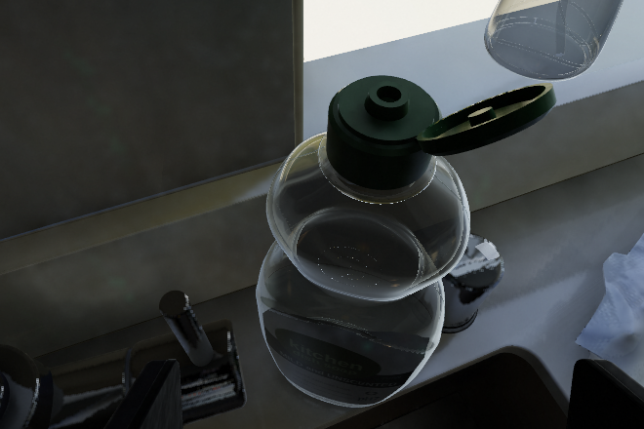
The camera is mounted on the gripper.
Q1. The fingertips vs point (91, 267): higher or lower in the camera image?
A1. The fingertips are lower in the camera image.

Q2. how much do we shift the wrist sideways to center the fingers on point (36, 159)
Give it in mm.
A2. Estimate: 134 millimeters left.

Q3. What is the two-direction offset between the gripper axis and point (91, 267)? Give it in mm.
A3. Go 128 millimeters left and 18 millimeters down.

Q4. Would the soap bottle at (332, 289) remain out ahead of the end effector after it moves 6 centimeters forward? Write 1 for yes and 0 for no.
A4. 0

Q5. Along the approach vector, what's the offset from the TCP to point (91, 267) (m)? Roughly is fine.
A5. About 0.13 meters along the axis.

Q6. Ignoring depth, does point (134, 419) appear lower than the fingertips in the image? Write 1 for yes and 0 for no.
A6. 1.

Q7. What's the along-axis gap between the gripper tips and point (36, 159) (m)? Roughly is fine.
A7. Something like 0.10 meters.

